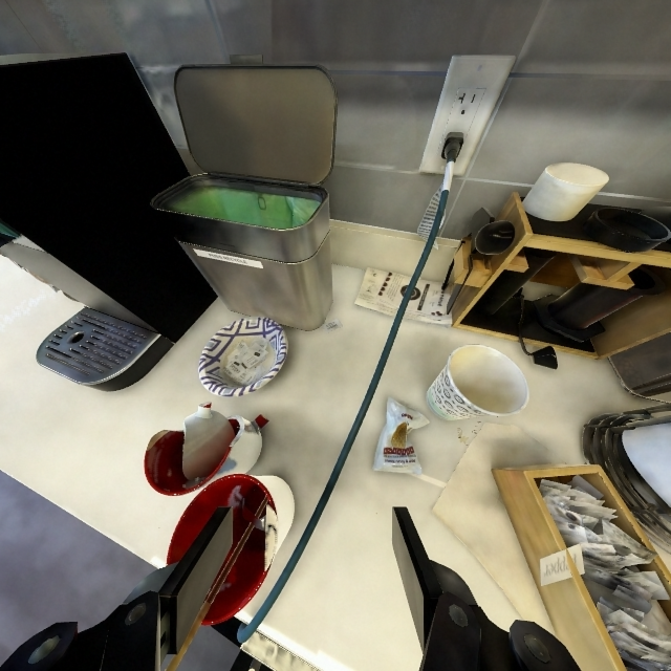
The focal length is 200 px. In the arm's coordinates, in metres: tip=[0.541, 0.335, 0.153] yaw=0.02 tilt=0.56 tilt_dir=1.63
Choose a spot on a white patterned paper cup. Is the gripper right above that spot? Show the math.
White patterned paper cup: at (467, 376)
Spot straight below the gripper: (329, 479)
Error right in the picture ≈ 0.212 m
Error up in the picture ≈ 0.132 m
Picture right, in the arm's axes = (cos(yaw), sin(yaw)) = (cos(0.02), sin(0.02)) = (1.000, 0.020)
Picture up, in the arm's axes = (-sin(yaw), cos(yaw)) = (-0.020, 1.000)
Move = error right × picture right + error up × picture up = 0.212 × (1.000, 0.020) + 0.132 × (-0.020, 1.000) = (0.209, 0.136) m
Goal = tip + move = (0.541, 0.335) + (0.209, 0.136) = (0.750, 0.471) m
Distance to move = √(0.209² + 0.136²) = 0.249 m
Lined up (within 0.02 m)? 0.249 ≥ 0.02, so no
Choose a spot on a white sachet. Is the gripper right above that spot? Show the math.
White sachet: at (389, 457)
Spot straight below the gripper: (329, 479)
Error right in the picture ≈ 0.084 m
Error up in the picture ≈ 0.025 m
Picture right, in the arm's axes = (cos(yaw), sin(yaw)) = (cos(0.02), sin(0.02)) = (1.000, 0.020)
Picture up, in the arm's axes = (-sin(yaw), cos(yaw)) = (-0.020, 1.000)
Move = error right × picture right + error up × picture up = 0.084 × (1.000, 0.020) + 0.025 × (-0.020, 1.000) = (0.084, 0.027) m
Goal = tip + move = (0.541, 0.335) + (0.084, 0.027) = (0.625, 0.362) m
Distance to move = √(0.084² + 0.027²) = 0.088 m
Lined up (within 0.02 m)? 0.088 ≥ 0.02, so no
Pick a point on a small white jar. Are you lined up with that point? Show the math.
Small white jar: at (565, 201)
Spot straight below the gripper: (329, 479)
Error right in the picture ≈ 0.293 m
Error up in the picture ≈ 0.289 m
Picture right, in the arm's axes = (cos(yaw), sin(yaw)) = (cos(0.02), sin(0.02)) = (1.000, 0.020)
Picture up, in the arm's axes = (-sin(yaw), cos(yaw)) = (-0.020, 1.000)
Move = error right × picture right + error up × picture up = 0.293 × (1.000, 0.020) + 0.289 × (-0.020, 1.000) = (0.287, 0.295) m
Goal = tip + move = (0.541, 0.335) + (0.287, 0.295) = (0.828, 0.630) m
Distance to move = √(0.287² + 0.295²) = 0.412 m
Lined up (within 0.02 m)? 0.412 ≥ 0.02, so no
